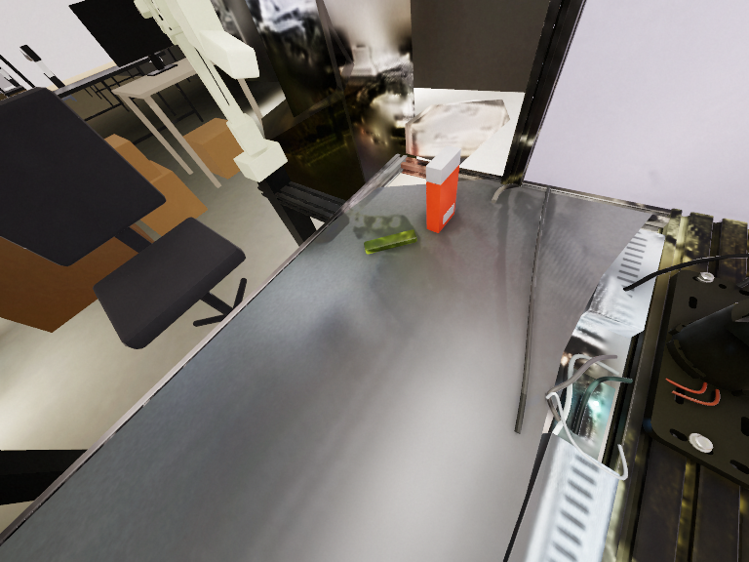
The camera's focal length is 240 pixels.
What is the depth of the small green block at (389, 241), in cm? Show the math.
Actual size ≈ 8.4 cm
Opposite edges: (364, 248), (416, 235)
Apparent size = √((416 - 364)² + (248 - 235)²) = 54 px
Depth = focal length · actual size / apparent size = 240 · 8.4 / 54 = 37.3 cm
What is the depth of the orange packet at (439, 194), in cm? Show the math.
Actual size ≈ 11.8 cm
Opposite edges: (435, 232), (445, 147)
Apparent size = √((445 - 435)² + (232 - 147)²) = 86 px
Depth = focal length · actual size / apparent size = 240 · 11.8 / 86 = 32.9 cm
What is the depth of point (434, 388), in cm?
26.0
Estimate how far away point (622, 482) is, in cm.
19.8
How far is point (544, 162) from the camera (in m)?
0.391
